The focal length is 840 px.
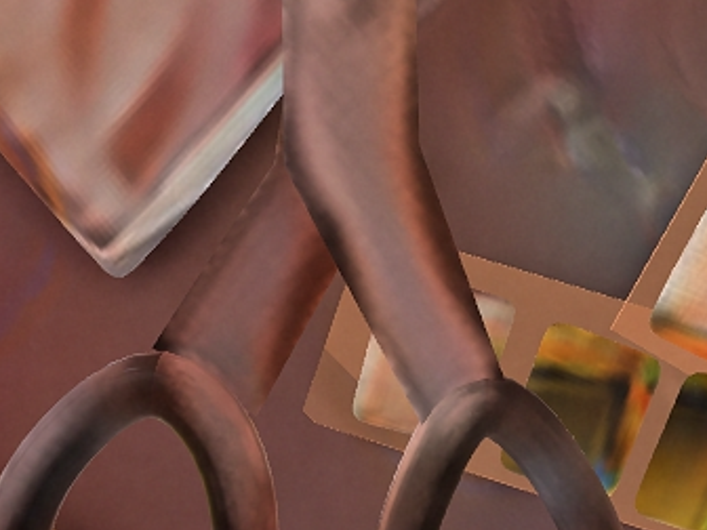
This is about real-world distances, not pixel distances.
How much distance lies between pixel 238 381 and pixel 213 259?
0.013m

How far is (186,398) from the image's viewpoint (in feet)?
0.270

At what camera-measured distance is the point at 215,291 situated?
8.5cm

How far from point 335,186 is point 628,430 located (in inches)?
6.05

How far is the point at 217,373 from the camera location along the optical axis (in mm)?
86

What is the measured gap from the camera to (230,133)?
20.0cm

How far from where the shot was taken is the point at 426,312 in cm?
8.2

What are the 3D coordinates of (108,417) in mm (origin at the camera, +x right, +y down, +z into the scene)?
(-24, 15, 83)

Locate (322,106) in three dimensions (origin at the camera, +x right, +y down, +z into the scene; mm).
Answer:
(-3, -15, 79)

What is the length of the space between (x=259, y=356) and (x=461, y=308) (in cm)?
2.1

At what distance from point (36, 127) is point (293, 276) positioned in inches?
5.48

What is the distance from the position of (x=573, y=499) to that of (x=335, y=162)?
0.041 metres

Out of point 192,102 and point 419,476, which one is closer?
point 419,476

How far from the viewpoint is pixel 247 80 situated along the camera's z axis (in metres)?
0.197

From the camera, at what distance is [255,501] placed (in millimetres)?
84

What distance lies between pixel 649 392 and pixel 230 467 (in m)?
0.151

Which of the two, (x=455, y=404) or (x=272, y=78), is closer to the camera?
(x=455, y=404)

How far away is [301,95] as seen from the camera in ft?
0.259

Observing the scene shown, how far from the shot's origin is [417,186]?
3.14 inches

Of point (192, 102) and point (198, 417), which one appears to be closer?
point (198, 417)

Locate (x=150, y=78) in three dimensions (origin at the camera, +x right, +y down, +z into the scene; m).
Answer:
(-0.047, -0.043, 0.198)
